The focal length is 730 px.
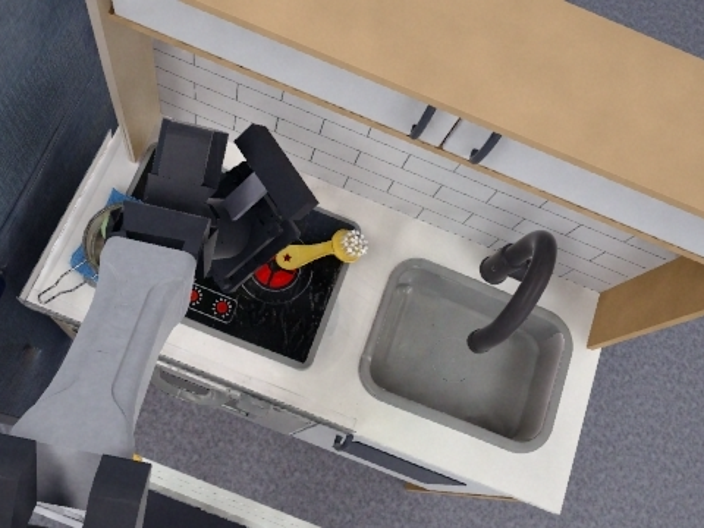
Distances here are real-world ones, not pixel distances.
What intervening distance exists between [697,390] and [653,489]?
9.61 inches

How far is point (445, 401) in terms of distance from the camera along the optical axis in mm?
938

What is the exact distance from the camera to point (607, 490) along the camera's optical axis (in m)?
1.545

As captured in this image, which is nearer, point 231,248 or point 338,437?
point 231,248

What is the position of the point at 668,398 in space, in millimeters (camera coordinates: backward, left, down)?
(-1627, -685, 291)

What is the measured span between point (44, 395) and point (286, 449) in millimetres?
1083

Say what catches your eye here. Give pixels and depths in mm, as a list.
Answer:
- silver metal saucepan [96, 247]: 829 mm
- yellow dish brush [341, 242]: 875 mm

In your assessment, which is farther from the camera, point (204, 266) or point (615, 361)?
point (615, 361)

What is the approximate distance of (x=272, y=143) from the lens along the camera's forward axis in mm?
659

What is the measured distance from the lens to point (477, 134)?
23.07 inches

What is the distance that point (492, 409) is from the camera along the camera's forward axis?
37.26 inches

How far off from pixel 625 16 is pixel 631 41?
152.9 cm

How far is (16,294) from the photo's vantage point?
101.6 cm

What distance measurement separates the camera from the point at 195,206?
589 mm

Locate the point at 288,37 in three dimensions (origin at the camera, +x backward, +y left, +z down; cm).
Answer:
(-47.0, 4.1, -14.6)

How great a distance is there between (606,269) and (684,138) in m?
0.390

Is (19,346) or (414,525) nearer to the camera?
(19,346)

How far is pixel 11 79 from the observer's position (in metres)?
0.750
